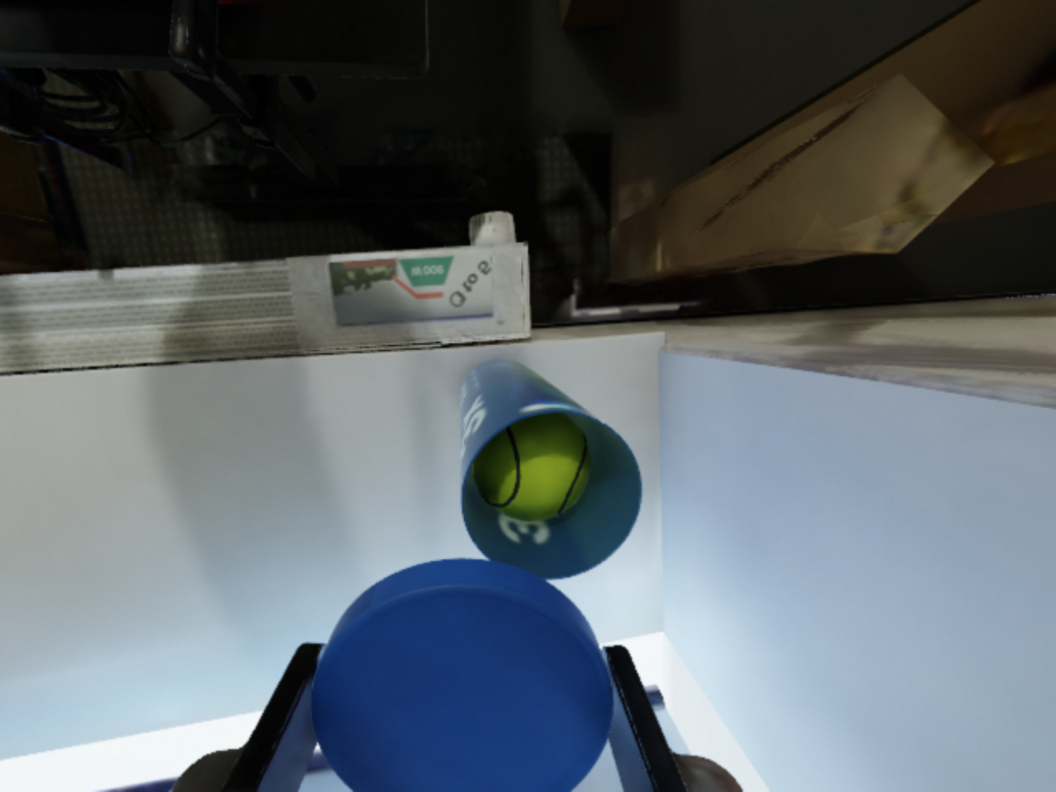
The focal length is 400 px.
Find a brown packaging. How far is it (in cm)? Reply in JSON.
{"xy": [883, 170], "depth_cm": 39.2}
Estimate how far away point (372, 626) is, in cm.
9.5
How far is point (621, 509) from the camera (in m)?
0.176
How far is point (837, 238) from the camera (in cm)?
45.0
